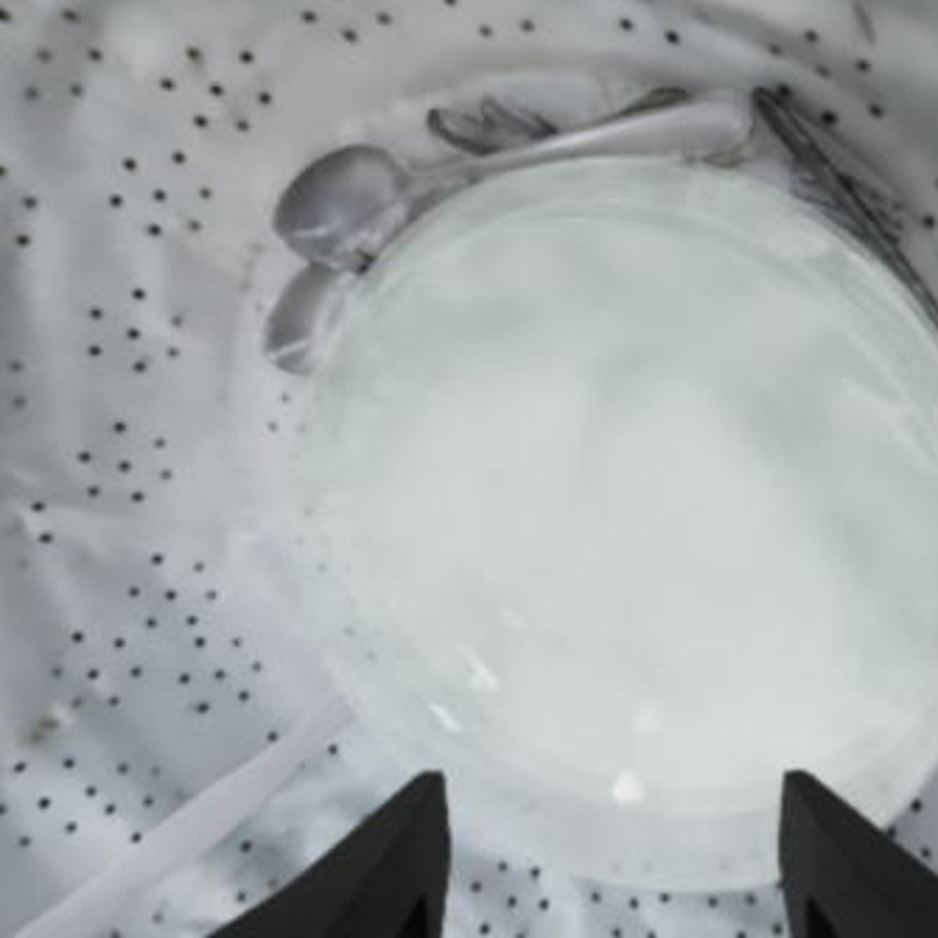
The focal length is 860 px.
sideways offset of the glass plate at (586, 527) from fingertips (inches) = 0.2 to the left
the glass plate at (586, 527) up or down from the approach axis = down
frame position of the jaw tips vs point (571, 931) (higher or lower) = higher
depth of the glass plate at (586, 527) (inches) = 11.5
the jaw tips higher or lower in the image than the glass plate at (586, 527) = lower
